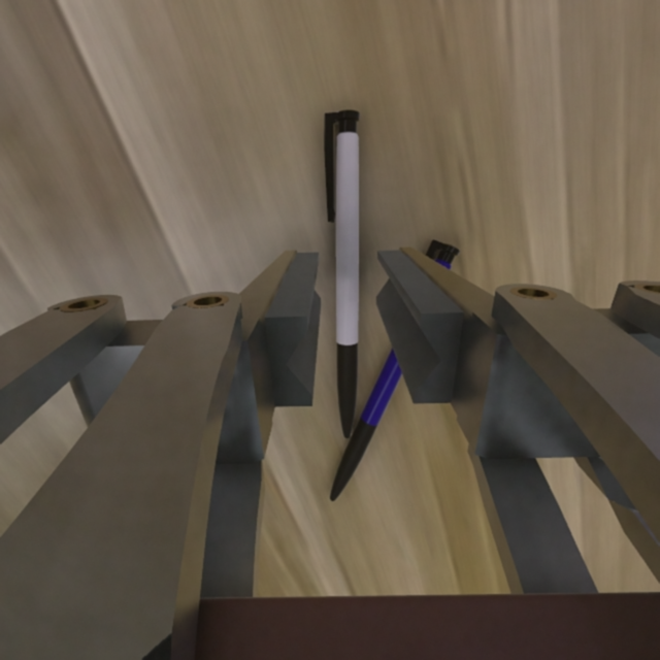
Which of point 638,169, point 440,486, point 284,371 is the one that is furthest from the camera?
point 440,486

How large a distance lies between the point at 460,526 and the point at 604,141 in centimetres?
21.8

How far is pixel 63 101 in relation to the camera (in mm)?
115

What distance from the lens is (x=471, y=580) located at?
228mm

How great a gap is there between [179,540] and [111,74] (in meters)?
0.154

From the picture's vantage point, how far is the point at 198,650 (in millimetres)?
16

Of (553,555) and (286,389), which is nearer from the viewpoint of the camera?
(553,555)

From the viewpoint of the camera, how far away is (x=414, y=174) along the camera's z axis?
0.139 m

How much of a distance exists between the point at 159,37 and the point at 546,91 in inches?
5.77

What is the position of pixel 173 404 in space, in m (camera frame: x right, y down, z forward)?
(-0.012, 0.006, 0.026)

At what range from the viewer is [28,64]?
11.1 cm

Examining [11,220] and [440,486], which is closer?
[11,220]

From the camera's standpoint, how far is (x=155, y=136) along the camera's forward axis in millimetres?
122

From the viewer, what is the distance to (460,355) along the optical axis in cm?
6.1

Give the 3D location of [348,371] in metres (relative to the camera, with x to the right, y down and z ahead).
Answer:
(0.008, 0.019, 0.153)

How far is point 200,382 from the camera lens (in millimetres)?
29

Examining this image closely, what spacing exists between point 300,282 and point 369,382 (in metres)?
0.099
